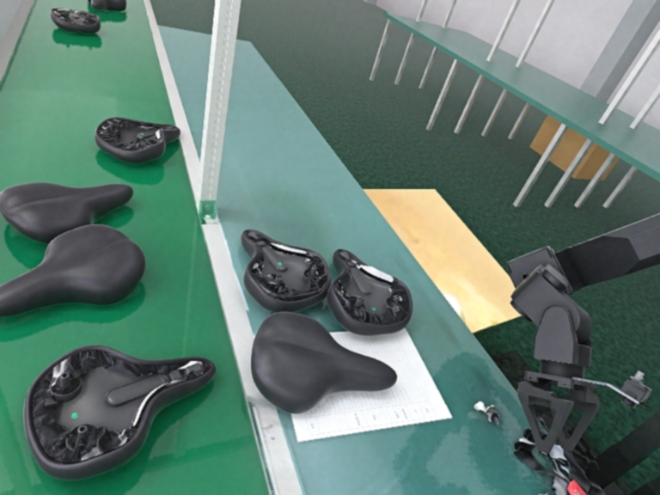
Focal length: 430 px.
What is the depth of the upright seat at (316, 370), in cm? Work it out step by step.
Physical size ≈ 14.8 cm
Edge pixels: (290, 413), (335, 341)
Size in the image = √((335 − 290)² + (413 − 341)²) = 85 px
Depth = focal length × physical size ÷ size in the image = 430 × 14.8 ÷ 85 = 74.9 cm
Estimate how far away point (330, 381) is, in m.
0.727
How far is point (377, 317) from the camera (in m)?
0.891
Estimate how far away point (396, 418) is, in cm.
76.1
